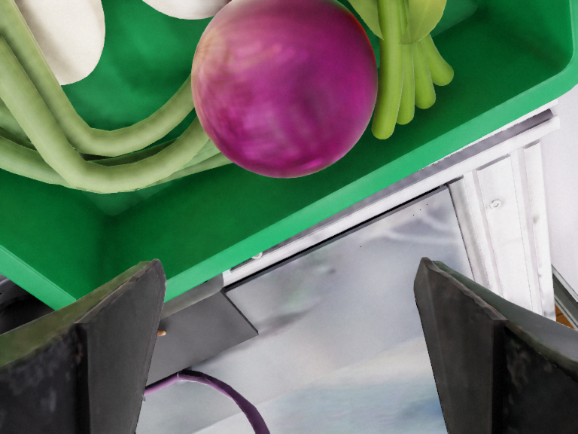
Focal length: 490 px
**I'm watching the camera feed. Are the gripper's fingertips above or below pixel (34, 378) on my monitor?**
Above

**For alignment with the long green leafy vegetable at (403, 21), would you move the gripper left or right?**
right

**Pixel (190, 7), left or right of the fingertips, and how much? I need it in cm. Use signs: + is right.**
-3.4

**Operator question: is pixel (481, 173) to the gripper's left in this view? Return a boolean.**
False

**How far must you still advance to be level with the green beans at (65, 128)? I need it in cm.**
5.5

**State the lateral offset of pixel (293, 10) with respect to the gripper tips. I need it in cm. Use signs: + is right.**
+0.1

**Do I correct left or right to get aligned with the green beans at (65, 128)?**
left

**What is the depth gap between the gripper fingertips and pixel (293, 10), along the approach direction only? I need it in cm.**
6.5

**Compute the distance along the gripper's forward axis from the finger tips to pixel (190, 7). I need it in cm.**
7.8

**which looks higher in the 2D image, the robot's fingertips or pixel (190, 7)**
Pixel (190, 7)

